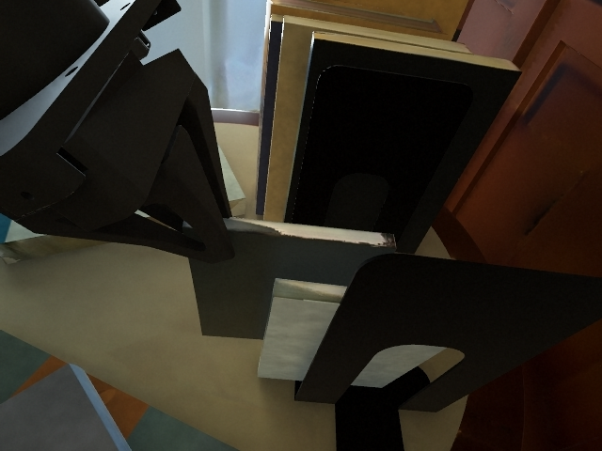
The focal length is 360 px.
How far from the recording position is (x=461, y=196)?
0.521 metres

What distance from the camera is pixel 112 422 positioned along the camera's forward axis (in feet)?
0.639

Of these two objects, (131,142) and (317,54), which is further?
(317,54)

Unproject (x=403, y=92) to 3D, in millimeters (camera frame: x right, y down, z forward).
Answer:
(74, -97, 260)

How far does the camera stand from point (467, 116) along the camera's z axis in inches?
11.16

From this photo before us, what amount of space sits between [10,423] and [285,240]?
0.167 metres

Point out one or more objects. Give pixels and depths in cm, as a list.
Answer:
- black bookend [391, 286]: 14.6 cm

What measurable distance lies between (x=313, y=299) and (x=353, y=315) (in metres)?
0.021

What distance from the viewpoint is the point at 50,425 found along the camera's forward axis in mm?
181

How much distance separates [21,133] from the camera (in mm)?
70

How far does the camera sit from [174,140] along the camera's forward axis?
0.108 meters

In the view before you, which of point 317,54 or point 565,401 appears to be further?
point 565,401

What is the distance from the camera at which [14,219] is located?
0.121 metres

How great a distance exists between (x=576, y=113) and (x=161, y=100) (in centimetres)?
39.8

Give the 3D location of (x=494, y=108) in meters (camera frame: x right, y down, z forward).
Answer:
(0.151, -0.091, 0.278)

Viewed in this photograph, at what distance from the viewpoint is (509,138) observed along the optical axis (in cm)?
44.0

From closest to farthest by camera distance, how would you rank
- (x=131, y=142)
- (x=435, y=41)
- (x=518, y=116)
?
(x=131, y=142) < (x=435, y=41) < (x=518, y=116)

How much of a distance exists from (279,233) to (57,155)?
10.1 centimetres
